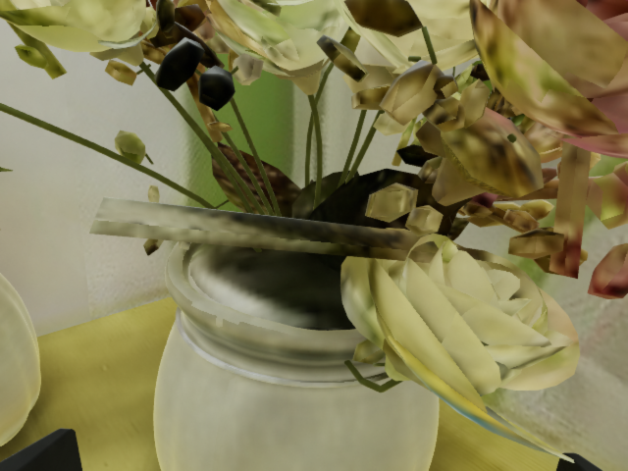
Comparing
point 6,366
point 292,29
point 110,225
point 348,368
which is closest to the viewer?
point 110,225

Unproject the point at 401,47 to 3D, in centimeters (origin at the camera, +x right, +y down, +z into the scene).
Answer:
(1.4, -3.0, 7.9)

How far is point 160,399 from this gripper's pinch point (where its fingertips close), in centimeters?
6.0

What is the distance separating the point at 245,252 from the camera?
141mm

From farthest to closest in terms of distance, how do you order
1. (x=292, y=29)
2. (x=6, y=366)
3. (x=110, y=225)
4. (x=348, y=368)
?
(x=6, y=366) > (x=348, y=368) > (x=292, y=29) > (x=110, y=225)

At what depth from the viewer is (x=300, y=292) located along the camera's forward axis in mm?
125

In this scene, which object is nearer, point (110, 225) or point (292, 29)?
point (110, 225)

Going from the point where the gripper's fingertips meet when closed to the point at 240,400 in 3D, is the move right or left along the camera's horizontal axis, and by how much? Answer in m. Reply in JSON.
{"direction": "left", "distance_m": 0.018}

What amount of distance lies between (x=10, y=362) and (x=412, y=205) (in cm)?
15.2

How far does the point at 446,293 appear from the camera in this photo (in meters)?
0.079

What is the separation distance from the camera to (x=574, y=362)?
89 mm

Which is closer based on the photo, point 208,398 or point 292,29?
point 292,29

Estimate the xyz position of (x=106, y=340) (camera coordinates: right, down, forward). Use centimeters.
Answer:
(-10.0, 5.1, 23.9)

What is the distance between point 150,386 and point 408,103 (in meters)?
0.187

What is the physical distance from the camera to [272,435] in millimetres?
122

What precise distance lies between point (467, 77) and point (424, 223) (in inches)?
3.40

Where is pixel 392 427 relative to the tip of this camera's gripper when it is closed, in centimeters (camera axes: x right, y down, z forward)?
(2.0, 0.2, 2.6)

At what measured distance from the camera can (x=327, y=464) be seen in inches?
4.83

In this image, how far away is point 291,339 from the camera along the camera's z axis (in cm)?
11.2

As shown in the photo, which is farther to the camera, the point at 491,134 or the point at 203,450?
the point at 203,450

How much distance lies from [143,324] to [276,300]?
0.512 ft

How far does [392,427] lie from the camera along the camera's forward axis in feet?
0.421

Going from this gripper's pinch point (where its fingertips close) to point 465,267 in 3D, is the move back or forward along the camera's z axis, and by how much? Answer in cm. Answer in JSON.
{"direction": "back", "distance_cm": 2.1}

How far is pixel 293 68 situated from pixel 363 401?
0.082 metres

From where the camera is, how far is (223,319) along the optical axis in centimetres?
11.6

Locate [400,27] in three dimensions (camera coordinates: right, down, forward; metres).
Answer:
(0.011, -0.026, 0.062)

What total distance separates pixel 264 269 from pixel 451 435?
4.40 inches
